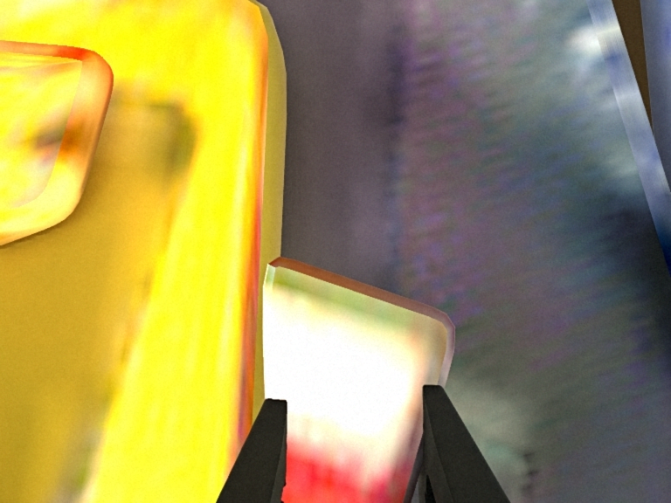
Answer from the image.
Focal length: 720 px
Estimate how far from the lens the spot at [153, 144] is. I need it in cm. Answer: Roughly 16.9 cm
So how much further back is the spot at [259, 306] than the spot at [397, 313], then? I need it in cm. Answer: Roughly 4.5 cm
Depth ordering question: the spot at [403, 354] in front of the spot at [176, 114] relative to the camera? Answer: Yes
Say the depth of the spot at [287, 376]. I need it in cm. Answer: Roughly 12.1 cm
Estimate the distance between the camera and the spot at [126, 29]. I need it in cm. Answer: Roughly 17.1 cm
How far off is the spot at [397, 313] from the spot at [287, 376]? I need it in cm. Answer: Roughly 2.1 cm
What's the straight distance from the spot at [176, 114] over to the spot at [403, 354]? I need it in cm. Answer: Roughly 8.5 cm
